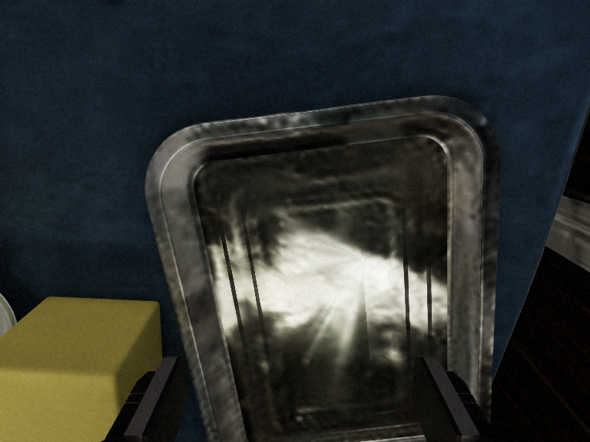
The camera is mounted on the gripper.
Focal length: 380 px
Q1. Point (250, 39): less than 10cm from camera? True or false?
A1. false

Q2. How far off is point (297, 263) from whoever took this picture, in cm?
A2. 23.3

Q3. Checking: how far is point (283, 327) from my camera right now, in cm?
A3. 24.6

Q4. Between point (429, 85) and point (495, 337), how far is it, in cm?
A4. 16.7

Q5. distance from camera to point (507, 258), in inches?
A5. 9.2

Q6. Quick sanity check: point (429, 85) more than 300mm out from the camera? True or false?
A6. false

